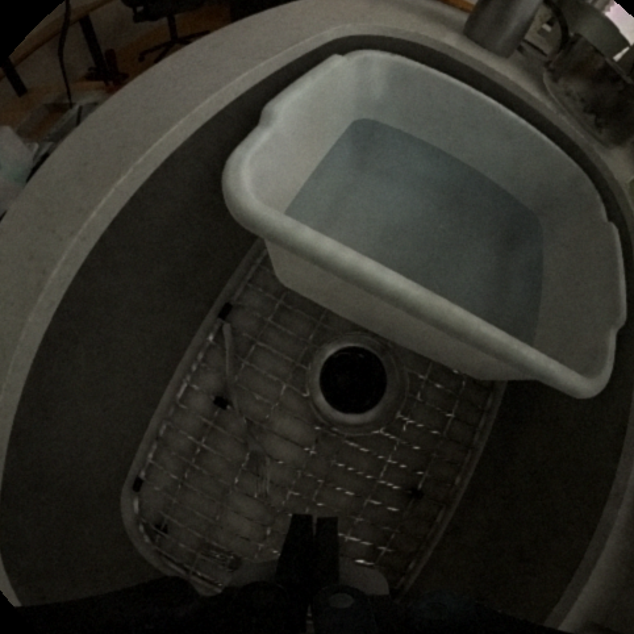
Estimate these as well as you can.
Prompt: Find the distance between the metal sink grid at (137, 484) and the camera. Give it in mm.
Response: 266 millimetres.

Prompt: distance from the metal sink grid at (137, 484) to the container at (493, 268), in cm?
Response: 48.9 centimetres.

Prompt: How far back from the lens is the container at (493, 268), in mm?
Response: 293 millimetres.

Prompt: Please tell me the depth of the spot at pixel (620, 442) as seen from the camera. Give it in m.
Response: 0.135 metres.

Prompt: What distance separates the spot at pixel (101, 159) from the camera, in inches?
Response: 5.1 inches.

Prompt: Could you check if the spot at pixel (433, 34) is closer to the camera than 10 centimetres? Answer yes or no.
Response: No.

